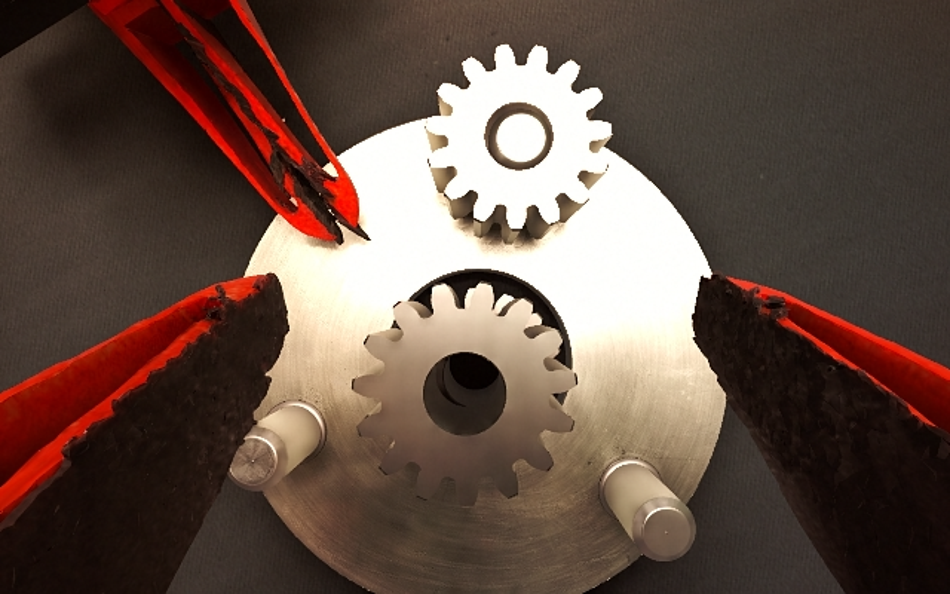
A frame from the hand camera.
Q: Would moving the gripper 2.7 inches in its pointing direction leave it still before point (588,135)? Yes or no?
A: no
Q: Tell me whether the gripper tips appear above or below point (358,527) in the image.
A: In the image, the gripper tips are above point (358,527).
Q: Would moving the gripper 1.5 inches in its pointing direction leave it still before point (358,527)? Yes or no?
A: no
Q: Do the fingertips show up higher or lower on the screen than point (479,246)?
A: In the photo, the fingertips appear lower than point (479,246).
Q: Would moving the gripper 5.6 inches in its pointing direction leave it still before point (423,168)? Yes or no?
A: no
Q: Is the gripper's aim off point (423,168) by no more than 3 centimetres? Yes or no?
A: yes
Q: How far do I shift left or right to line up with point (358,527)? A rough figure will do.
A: 3 centimetres to the left to line up with point (358,527).
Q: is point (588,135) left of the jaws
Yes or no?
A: no
